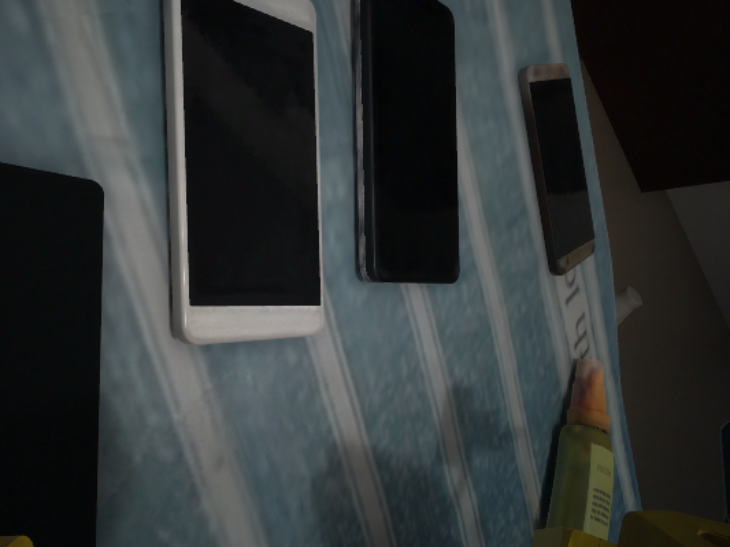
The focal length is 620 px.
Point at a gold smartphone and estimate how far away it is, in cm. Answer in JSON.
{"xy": [558, 207], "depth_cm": 44.7}
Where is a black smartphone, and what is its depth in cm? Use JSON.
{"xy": [422, 87], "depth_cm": 33.3}
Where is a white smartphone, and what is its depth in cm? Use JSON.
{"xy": [256, 263], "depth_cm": 25.4}
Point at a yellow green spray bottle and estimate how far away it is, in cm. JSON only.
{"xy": [593, 459], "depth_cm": 42.2}
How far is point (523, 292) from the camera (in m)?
0.43
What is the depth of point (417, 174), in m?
0.33
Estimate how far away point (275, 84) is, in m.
0.26
